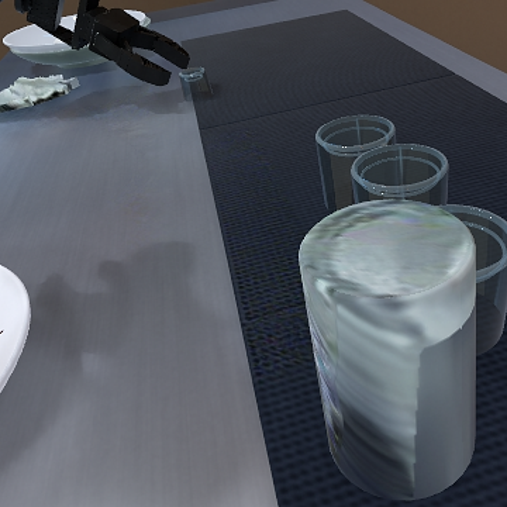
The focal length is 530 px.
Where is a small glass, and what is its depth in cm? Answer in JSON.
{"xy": [190, 76], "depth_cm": 87.1}
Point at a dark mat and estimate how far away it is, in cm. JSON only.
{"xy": [290, 78], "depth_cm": 93.2}
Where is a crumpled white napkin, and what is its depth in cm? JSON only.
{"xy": [34, 95], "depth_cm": 99.0}
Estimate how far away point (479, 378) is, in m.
0.358
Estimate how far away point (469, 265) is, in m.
0.233
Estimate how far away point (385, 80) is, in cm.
86.2
